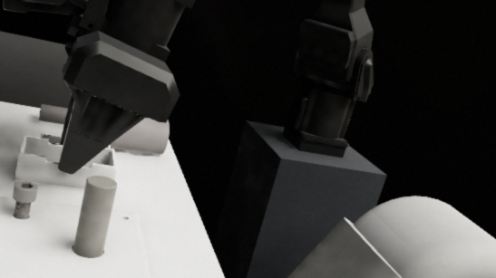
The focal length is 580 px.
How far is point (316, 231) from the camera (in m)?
0.69
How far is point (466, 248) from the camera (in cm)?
47.7
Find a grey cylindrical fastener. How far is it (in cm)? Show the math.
Pixel: (26, 196)
Edges: (25, 181), (25, 219)
Span in the image = 219 - 181 = 38 px
Real span ≈ 2.2 cm
Distance from the camera = focal length × real span / span in the image = 580 × 2.2 / 38 = 33.6 cm
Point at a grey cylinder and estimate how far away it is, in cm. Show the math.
Pixel: (84, 238)
Edges: (86, 258), (103, 176)
Span in the image = √((103 - 86)² + (258 - 176)²) = 84 px
Real span ≈ 4.5 cm
Distance from the camera = focal length × real span / span in the image = 580 × 4.5 / 84 = 31.1 cm
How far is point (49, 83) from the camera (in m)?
0.68
